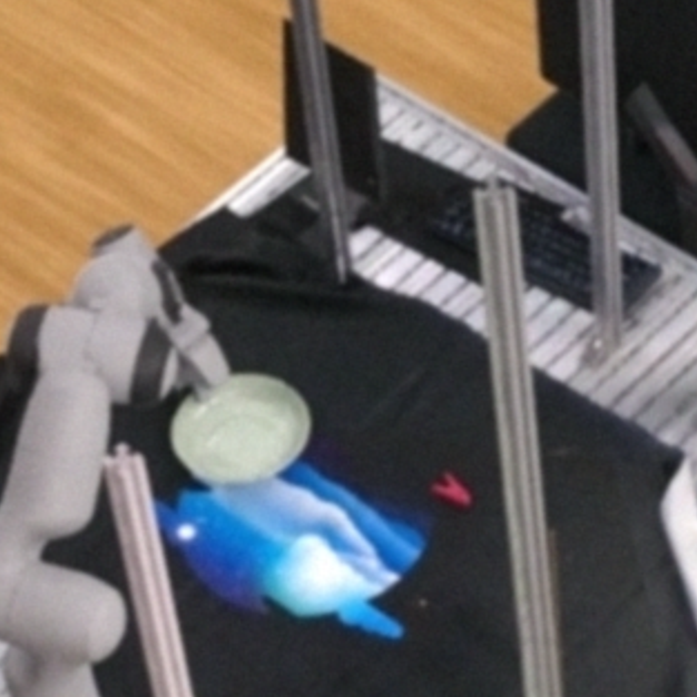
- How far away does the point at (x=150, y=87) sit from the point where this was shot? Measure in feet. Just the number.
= 19.9
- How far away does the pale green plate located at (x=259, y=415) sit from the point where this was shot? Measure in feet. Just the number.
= 14.9
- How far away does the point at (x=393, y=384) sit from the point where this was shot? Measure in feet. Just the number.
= 14.9
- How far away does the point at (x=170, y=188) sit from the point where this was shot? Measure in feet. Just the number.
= 19.3
